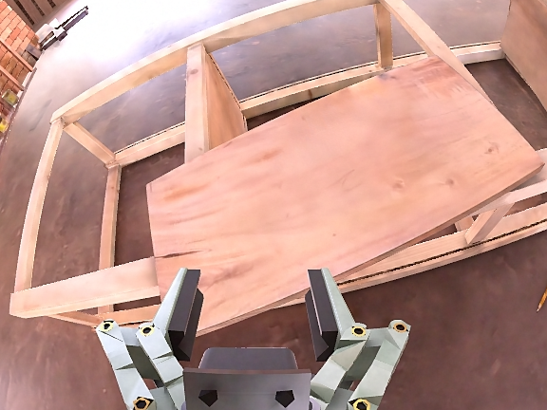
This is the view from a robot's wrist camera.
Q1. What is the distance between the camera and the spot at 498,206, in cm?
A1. Its depth is about 34.9 centimeters.

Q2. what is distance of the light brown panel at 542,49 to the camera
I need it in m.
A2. Somewhere near 0.545 meters.

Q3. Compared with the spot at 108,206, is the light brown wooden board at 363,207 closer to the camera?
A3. yes

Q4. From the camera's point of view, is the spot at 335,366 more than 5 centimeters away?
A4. yes

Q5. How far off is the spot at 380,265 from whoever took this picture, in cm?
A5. The spot at 380,265 sits about 58.0 centimeters away.

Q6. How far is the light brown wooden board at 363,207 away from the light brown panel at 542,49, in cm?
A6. Straight line: 76.6 centimeters.

